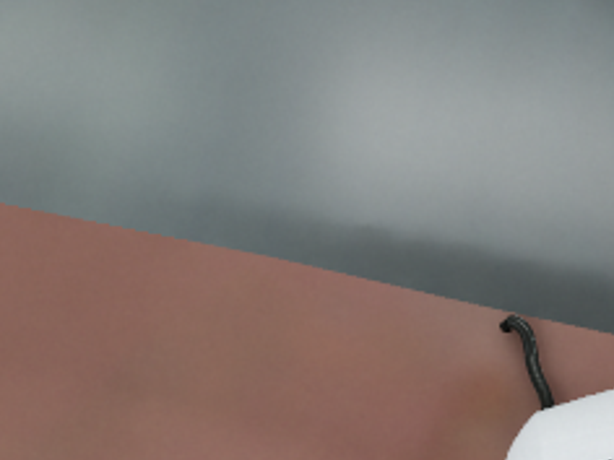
Input: Find the depth of the point at 160,318. I need it in meters.
Output: 1.02 m.
Input: I want to know how far the point at 589,191 is from the camera. I need it in meters.
Output: 1.79 m.
Input: The point at 508,29 is how far from the camera (meters)?
Output: 1.94 m.
Input: Determine the additional camera distance of the point at 209,89 over the point at 102,414. I need it in meters.
Output: 0.99 m.
Input: Estimate the distance between the camera and the point at 152,92. I need it in meters.
Output: 1.99 m.
Input: how far between the point at 282,445 and the point at 209,89
I need it in meters.
Output: 1.10 m.
Input: Distance of the point at 508,29 relative to the point at 589,191 (meters)?
Output: 0.32 m.
Input: what is distance between the point at 102,414 and the point at 160,318
I need it in meters.
Output: 0.09 m.
